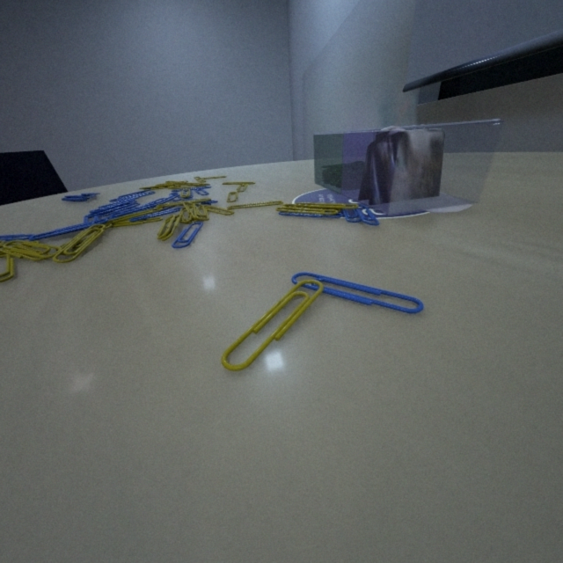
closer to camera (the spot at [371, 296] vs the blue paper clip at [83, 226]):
the spot at [371, 296]
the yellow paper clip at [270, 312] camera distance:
4in
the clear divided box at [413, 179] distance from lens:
7in
